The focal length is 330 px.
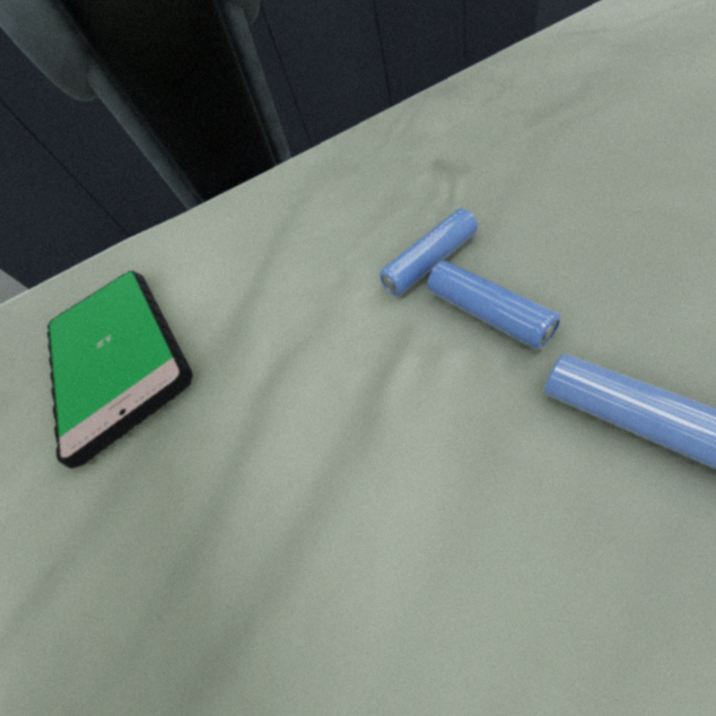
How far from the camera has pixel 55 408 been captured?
0.209 meters

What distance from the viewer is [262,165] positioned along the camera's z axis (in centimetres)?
57.6

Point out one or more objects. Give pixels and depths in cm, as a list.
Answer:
- blue battery (648, 403): 10.5 cm
- green smartphone (111, 384): 20.7 cm

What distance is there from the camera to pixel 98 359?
0.226 metres

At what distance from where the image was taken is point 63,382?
0.222m

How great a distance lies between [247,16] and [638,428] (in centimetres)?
62.3

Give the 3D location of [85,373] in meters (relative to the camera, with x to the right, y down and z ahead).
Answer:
(-0.172, 0.010, 0.221)

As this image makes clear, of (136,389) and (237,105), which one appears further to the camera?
(237,105)

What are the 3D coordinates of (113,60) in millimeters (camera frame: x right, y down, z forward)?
(-271, -334, 393)

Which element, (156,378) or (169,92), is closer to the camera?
(156,378)

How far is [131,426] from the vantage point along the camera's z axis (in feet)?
0.620

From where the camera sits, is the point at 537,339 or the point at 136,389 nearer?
the point at 537,339

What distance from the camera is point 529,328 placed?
138 mm

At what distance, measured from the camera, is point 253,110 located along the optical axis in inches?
20.18

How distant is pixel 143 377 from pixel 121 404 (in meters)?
0.018

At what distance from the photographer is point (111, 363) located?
8.64 inches

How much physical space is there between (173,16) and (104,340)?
0.388 m

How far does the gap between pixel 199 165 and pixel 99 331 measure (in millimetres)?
393
